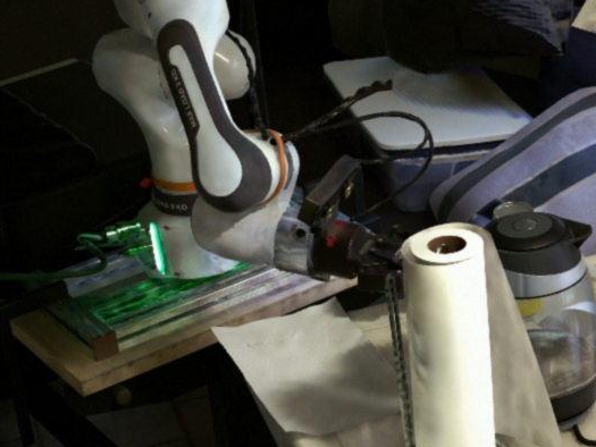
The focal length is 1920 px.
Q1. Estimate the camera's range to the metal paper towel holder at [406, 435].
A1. The metal paper towel holder at [406, 435] sits about 7.3 feet away.

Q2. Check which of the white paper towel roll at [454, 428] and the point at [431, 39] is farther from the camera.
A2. I think the point at [431, 39].

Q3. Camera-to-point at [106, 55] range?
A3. It's 9.5 feet away.

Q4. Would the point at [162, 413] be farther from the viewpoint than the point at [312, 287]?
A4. Yes

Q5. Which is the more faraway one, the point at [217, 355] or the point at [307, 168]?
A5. the point at [307, 168]

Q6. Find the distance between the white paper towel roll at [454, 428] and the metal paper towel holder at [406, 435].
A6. Roughly 0.3 feet in a straight line.

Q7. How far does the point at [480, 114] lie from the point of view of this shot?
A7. Close to 12.7 feet.

